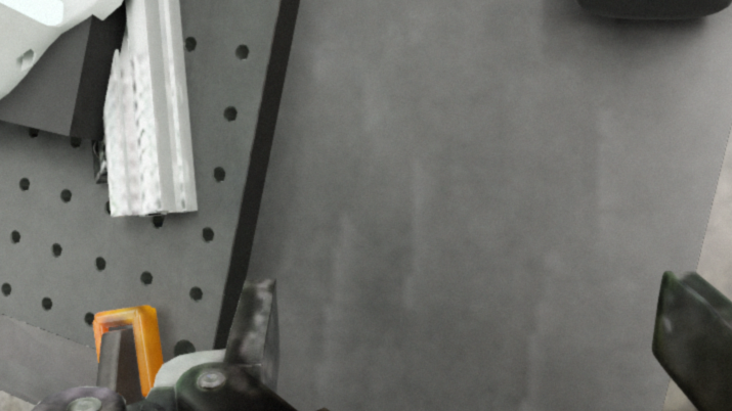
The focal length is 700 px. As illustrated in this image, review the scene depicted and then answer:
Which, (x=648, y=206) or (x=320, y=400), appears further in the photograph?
(x=320, y=400)

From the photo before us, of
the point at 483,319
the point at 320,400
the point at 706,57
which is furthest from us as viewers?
the point at 320,400

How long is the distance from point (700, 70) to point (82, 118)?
22.3 centimetres

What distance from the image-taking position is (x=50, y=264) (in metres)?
0.317

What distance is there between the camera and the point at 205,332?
0.944 ft

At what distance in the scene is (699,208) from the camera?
24.0cm

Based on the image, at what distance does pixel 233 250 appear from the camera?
0.285m

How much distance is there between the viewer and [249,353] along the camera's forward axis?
0.123 meters

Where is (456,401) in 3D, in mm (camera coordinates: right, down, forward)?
(34, 74, 268)

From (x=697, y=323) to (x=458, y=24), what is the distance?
15.8cm

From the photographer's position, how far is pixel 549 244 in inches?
10.11

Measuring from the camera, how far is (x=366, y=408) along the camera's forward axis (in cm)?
28.1

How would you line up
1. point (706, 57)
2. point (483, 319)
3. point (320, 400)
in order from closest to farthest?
point (706, 57), point (483, 319), point (320, 400)

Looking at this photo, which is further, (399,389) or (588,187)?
(399,389)

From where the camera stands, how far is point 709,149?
23.9 cm

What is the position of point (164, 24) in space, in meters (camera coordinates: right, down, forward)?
(-0.084, -0.075, 0.288)

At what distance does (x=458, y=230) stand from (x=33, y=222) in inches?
7.71

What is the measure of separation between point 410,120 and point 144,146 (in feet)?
0.338

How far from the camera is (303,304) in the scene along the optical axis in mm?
290

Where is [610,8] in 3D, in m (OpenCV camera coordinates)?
(0.080, -0.065, 0.233)

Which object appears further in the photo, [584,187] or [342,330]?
[342,330]

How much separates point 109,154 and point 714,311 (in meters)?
0.220

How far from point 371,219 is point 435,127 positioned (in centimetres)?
4.4
